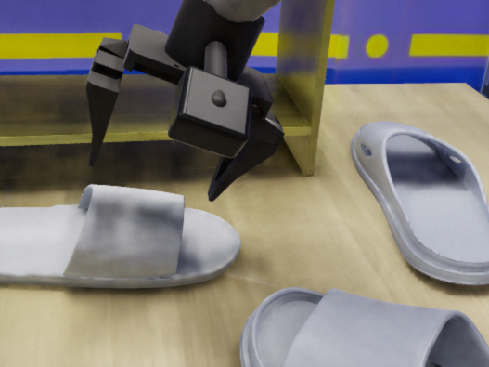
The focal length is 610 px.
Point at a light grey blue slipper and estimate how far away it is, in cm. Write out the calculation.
Location: (178, 242)
Opposite edges: (120, 186), (120, 288)
Apparent size = 288 − 186 = 102 px
True size ≈ 8.2 cm
Distance = focal length × true size ÷ apparent size = 610 × 8.2 ÷ 102 = 49.0 cm
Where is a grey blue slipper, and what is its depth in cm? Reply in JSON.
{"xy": [432, 229], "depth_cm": 53.0}
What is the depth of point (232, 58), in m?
0.403
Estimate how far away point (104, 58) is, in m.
0.411
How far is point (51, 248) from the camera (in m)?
0.470
